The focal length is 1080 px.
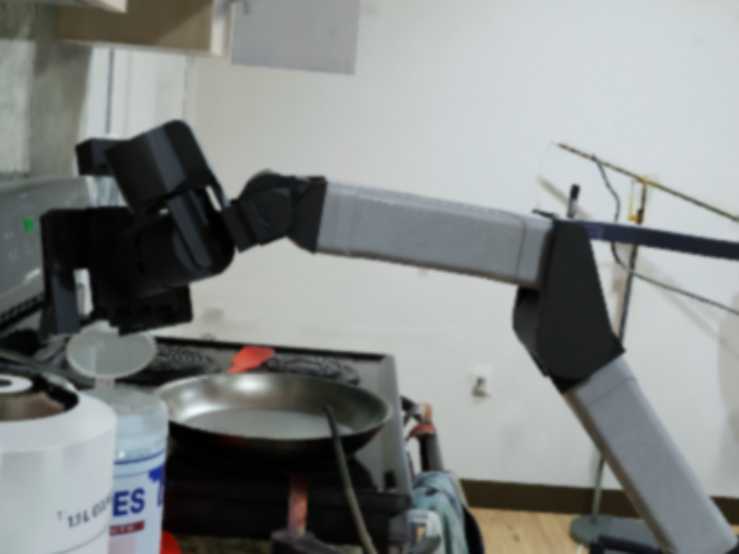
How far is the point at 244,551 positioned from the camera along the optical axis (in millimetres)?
1223

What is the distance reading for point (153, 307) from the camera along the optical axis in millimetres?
908

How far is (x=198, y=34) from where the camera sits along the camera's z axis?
6.306 feet

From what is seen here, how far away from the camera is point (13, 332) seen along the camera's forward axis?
1.588 metres

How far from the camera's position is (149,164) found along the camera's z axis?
0.805m

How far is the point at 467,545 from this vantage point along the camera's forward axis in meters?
1.465

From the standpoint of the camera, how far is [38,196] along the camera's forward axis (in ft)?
5.469

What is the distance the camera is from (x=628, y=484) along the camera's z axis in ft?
2.895
